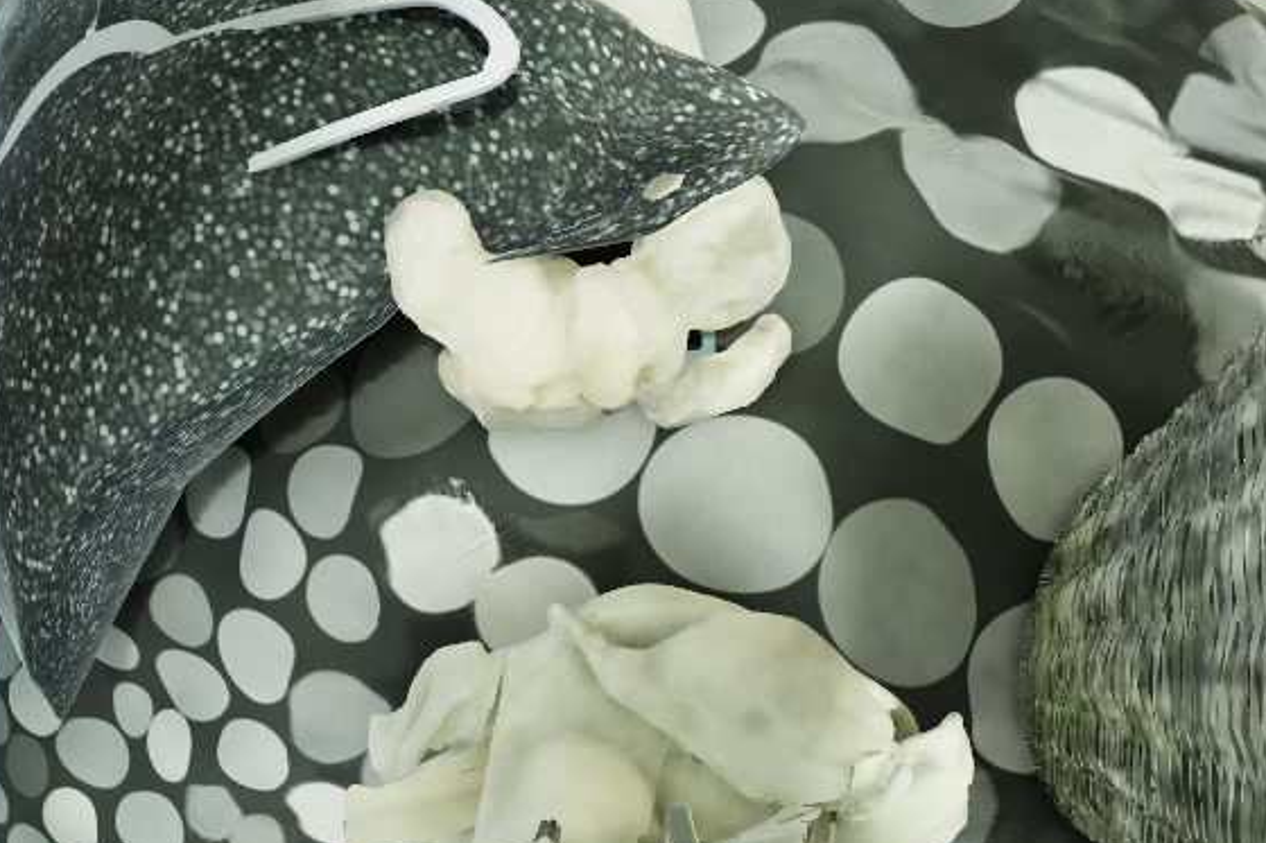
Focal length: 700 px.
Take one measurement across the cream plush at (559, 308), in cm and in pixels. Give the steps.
Real span: about 14.1 cm
Endpoints: (407, 316), (772, 298)
Span in the image = sqrt((772 - 407)^2 + (316 - 298)^2) = 365 px
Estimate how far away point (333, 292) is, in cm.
23.7
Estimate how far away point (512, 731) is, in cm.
19.9
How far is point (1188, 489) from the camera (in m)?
0.147
